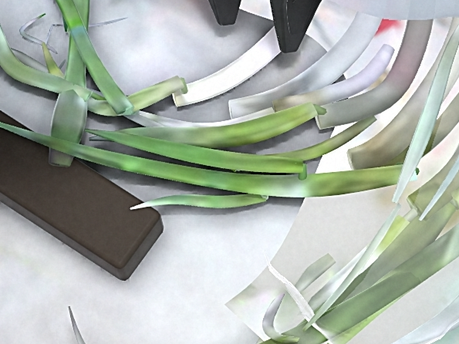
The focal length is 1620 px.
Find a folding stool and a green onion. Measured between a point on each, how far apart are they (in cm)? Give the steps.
Folding stool: at (106, 241), depth: about 75.1 cm
Green onion: at (259, 103), depth: about 79.2 cm
Gap across the image: about 9.5 cm
Depth gap = 79.2 - 75.1 = 4.1 cm
Total distance = sqrt(gap across the image^2 + depth gap^2) = sqrt(9.5^2 + 4.1^2) = 10.3 cm
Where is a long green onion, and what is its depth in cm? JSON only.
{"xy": [185, 92], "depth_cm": 79.2}
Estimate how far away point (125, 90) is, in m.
0.807
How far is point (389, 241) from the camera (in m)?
0.764
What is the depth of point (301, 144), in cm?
79.6
